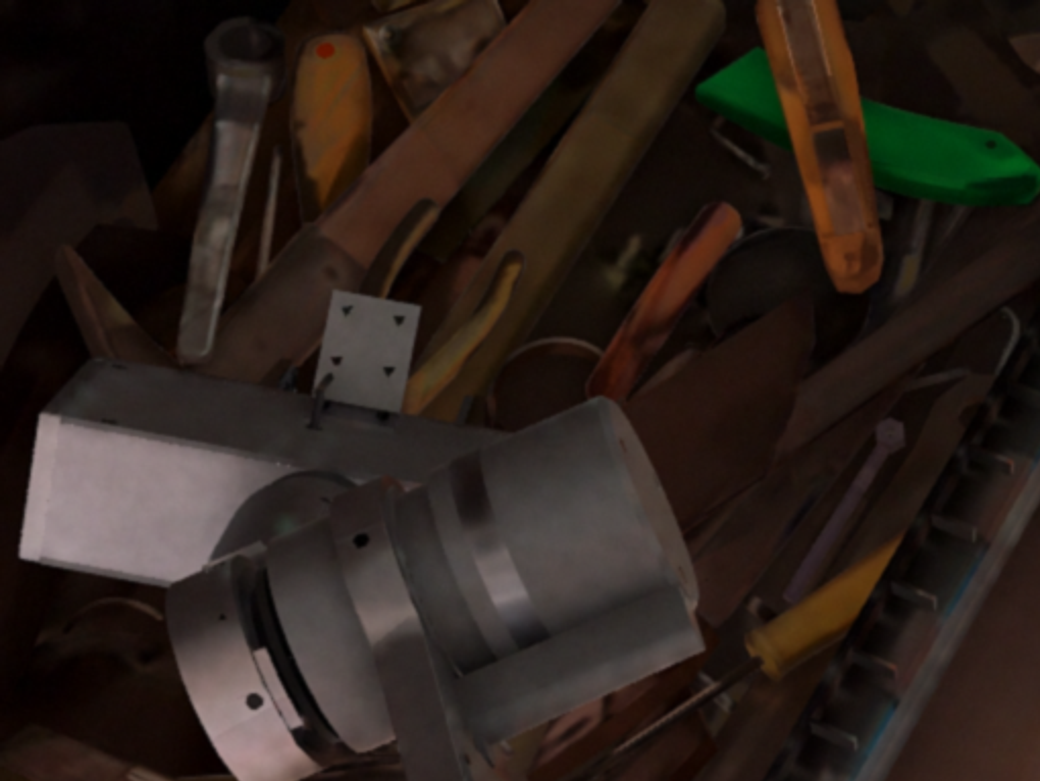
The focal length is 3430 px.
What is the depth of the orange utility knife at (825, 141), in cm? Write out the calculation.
Actual size ≈ 2.7 cm
Edge pixels: (793, 151), (864, 131)
Size in pixels = √((864 − 793)² + (151 − 131)²) = 74 px
Depth = focal length × actual size ÷ size in pixels = 3430 × 2.7 ÷ 74 = 125.1 cm
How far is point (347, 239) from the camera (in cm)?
120.5
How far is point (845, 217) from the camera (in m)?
1.20
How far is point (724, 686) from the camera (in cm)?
112.0
